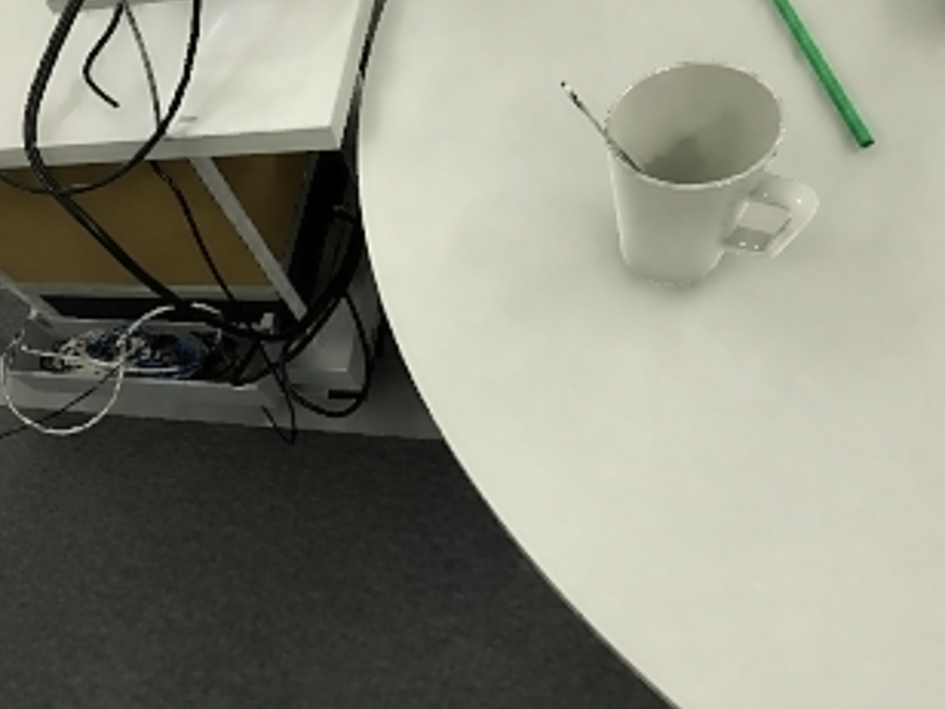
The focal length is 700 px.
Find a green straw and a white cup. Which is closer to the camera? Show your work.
Green straw: pixel (817, 62), depth ≈ 48.6 cm
White cup: pixel (716, 133), depth ≈ 41.0 cm
Compare the depths: 41.0 < 48.6
Closer to the camera: white cup
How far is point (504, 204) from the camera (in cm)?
51.2
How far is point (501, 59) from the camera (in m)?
0.574
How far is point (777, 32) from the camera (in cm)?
51.5
